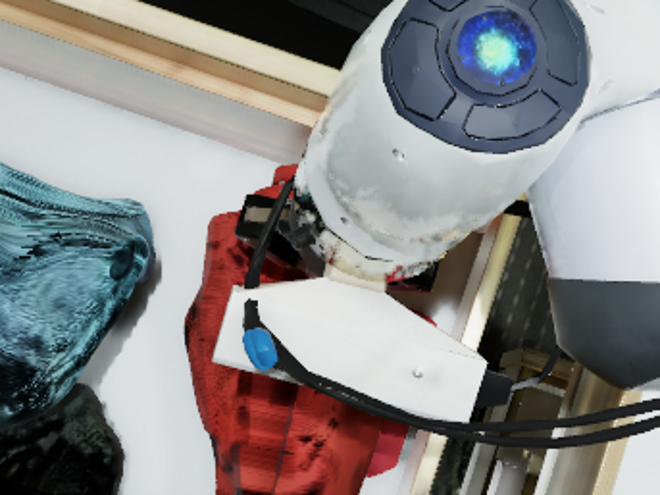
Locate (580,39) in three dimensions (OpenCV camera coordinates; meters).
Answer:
(0.086, -0.071, 0.311)

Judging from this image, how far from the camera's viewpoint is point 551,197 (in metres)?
0.38

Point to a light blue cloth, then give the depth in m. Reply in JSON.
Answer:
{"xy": [27, 289], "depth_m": 0.631}

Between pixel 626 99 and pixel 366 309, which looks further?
pixel 366 309

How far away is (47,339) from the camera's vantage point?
627 mm

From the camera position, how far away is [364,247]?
0.41m

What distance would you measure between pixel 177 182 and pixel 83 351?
180 mm

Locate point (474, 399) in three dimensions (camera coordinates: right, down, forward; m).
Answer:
(0.074, 0.078, 0.460)

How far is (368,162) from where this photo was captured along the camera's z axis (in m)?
0.34

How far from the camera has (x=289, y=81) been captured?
58.5 cm

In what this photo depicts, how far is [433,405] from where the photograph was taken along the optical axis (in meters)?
0.46

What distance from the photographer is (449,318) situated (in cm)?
74.1

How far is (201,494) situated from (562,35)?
1.733 feet

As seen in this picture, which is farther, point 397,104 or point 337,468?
point 337,468

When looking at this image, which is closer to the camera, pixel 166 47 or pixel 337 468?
pixel 166 47

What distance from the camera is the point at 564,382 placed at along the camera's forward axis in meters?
1.08

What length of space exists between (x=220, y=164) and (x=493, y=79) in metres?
0.49

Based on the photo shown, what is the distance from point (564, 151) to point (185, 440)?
18.35 inches
